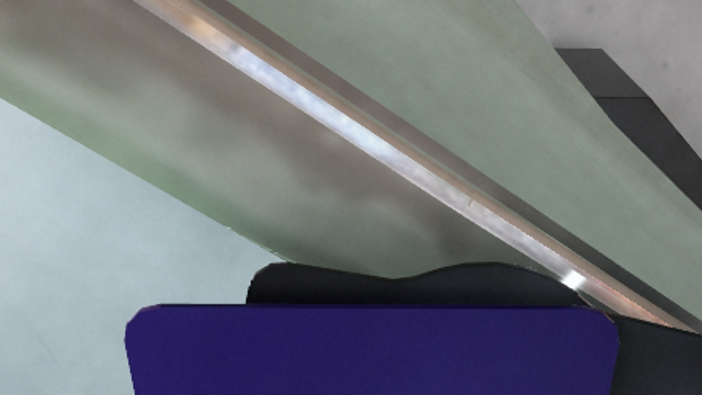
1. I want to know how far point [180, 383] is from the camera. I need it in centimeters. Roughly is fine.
Its depth is about 11 centimeters.
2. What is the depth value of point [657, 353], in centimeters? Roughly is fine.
Roughly 11 centimeters from the viewpoint.
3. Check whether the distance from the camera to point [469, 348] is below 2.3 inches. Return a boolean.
False
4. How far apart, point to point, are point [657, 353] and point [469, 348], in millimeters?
Around 29 millimeters.
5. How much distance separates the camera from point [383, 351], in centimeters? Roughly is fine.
10 centimeters, roughly.
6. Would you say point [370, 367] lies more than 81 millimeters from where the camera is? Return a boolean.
True
